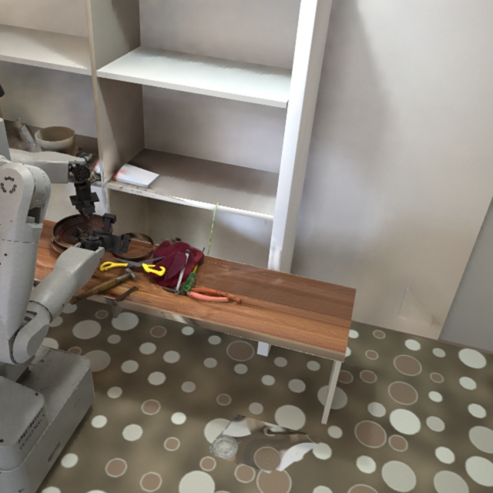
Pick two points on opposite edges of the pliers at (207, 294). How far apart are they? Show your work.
Real size ≈ 23.5 cm
Edges: (179, 289), (241, 301)
Size in pixels = √((241 − 179)² + (301 − 289)²) = 63 px
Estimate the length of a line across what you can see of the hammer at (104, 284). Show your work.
Real size ≈ 22.2 cm
Edges: (77, 295), (133, 273)
Size in pixels = √((133 − 77)² + (295 − 273)²) = 60 px
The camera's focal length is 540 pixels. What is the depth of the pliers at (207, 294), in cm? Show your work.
Depth = focal length × real size / size in pixels = 540 × 23.5 / 63 = 201.4 cm
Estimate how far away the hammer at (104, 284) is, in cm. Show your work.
Depth = focal length × real size / size in pixels = 540 × 22.2 / 60 = 199.8 cm
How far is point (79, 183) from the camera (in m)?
2.06
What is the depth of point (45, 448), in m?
1.79
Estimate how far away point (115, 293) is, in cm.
197.4
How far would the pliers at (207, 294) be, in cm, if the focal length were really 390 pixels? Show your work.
Depth = focal length × real size / size in pixels = 390 × 23.5 / 63 = 145.5 cm
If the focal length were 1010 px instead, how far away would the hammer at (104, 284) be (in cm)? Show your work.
Depth = focal length × real size / size in pixels = 1010 × 22.2 / 60 = 373.7 cm
